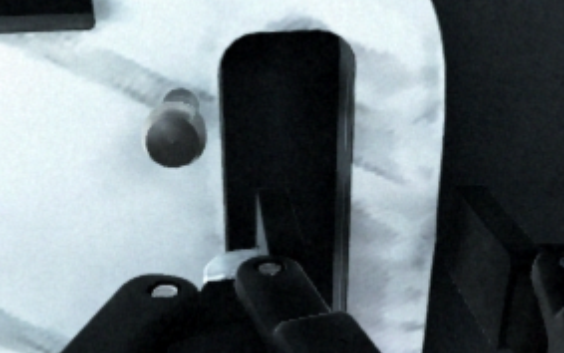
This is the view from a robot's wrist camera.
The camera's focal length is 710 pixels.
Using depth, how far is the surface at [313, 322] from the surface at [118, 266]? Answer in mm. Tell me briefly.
Looks like 78 mm.
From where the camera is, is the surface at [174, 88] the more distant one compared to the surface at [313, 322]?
yep
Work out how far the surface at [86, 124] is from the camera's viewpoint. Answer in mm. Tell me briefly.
About 152 mm from the camera.
